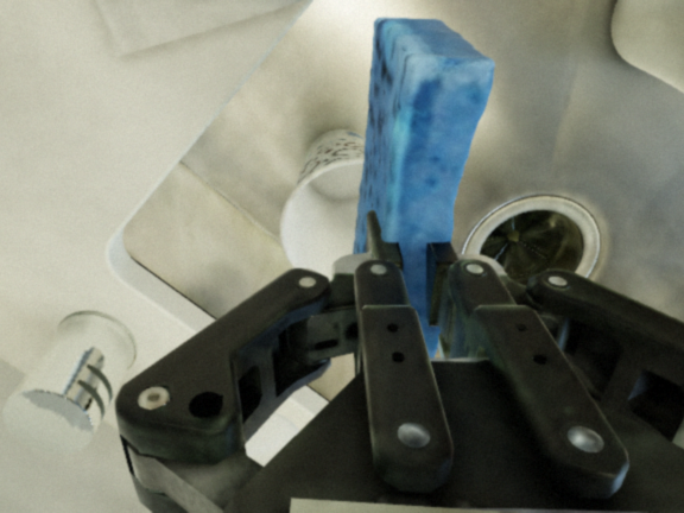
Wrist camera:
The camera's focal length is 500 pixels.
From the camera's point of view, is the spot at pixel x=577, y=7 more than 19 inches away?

Nope

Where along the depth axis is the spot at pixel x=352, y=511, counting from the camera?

2.7 inches

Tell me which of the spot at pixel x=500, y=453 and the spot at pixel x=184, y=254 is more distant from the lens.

The spot at pixel x=184, y=254

